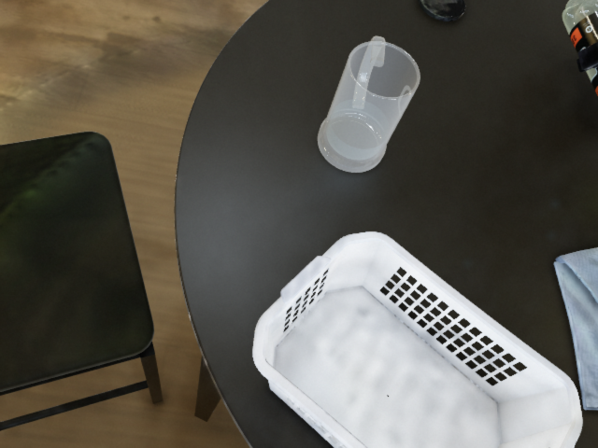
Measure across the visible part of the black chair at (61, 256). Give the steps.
Physical span ≈ 51.8 cm
Endpoints: (47, 137), (80, 407)
Apparent span = sqrt((80 - 47)^2 + (407 - 137)^2) = 272 px
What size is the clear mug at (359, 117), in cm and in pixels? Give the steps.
Physical span ≈ 16.6 cm
Endpoints: (336, 166), (395, 45)
Apparent span = sqrt((395 - 336)^2 + (166 - 45)^2) = 135 px
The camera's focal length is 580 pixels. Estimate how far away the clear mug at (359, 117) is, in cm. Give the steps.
Distance = focal length * physical span / apparent span = 580 * 16.6 / 135 = 71.3 cm
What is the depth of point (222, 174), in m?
0.724
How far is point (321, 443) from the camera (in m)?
0.600
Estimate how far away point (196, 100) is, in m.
0.768
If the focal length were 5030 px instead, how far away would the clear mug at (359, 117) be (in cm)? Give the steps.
Distance = focal length * physical span / apparent span = 5030 * 16.6 / 135 = 618.5 cm
